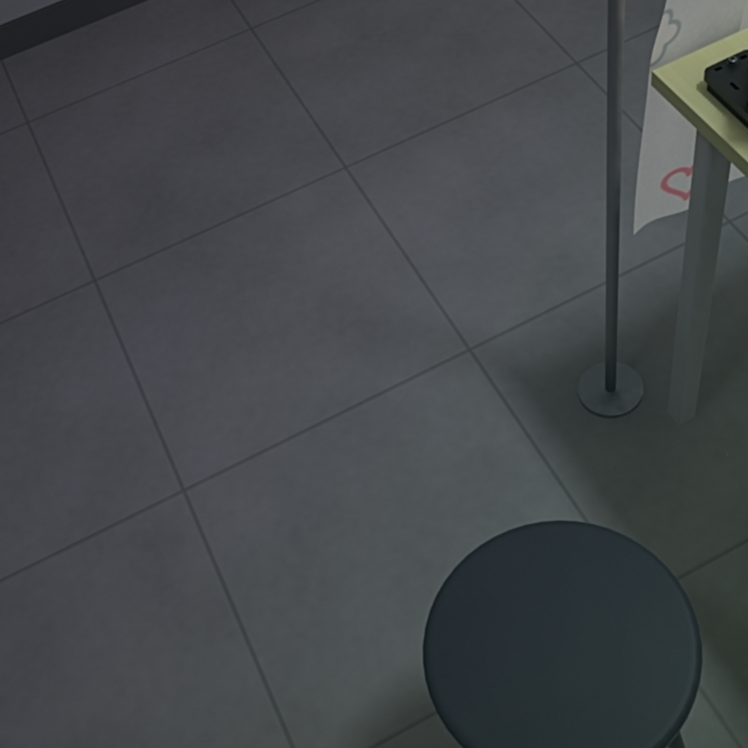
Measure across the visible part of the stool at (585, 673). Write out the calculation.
Actual size ~ 30.6 cm
Opposite edges: (452, 737), (697, 620)
Apparent size = sqrt((697 - 452)**2 + (737 - 620)**2) = 272 px
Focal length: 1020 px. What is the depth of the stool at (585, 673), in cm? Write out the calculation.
Depth = focal length * actual size / apparent size = 1020 * 30.6 / 272 = 114.8 cm
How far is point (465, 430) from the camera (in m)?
1.874
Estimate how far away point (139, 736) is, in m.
1.639
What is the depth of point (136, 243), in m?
2.229
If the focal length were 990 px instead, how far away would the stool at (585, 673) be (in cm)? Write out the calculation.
Depth = focal length * actual size / apparent size = 990 * 30.6 / 272 = 111.4 cm
